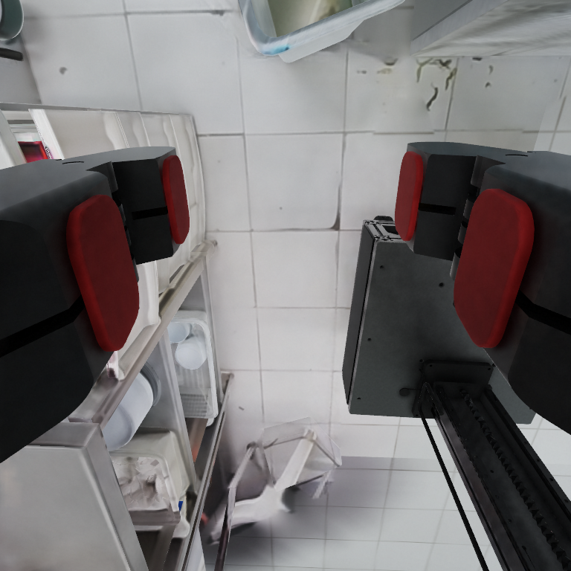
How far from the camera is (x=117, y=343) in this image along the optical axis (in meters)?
0.080

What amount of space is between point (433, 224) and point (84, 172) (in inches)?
4.55

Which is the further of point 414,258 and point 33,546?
point 414,258

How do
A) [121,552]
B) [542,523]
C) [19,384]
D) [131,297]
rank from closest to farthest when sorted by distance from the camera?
1. [19,384]
2. [131,297]
3. [121,552]
4. [542,523]

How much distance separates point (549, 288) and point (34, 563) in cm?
79.1

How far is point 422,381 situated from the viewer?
2.956ft

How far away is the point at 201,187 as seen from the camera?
3.607 ft

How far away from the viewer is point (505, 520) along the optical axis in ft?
1.865

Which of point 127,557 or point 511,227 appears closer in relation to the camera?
point 511,227

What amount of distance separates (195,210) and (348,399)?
2.445ft

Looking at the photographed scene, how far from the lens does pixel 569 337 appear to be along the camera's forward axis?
60mm

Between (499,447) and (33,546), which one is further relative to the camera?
(499,447)

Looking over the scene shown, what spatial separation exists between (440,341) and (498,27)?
2.114ft

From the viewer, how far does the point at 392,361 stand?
89.5 cm

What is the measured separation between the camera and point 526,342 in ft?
0.219

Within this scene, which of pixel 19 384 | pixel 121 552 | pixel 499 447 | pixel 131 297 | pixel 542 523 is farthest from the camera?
pixel 499 447

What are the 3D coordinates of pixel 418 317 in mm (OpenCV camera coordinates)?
(322, 77, 834)

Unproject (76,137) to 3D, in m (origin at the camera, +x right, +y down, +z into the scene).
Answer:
(-0.285, -0.202, 0.470)

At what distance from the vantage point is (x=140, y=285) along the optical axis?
638 mm

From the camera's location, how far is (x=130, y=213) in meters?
0.125

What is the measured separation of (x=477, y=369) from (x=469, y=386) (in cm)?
5.6

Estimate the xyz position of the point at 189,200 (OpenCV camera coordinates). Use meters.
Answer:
(-0.287, -0.256, 1.034)

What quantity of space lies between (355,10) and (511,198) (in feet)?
2.057
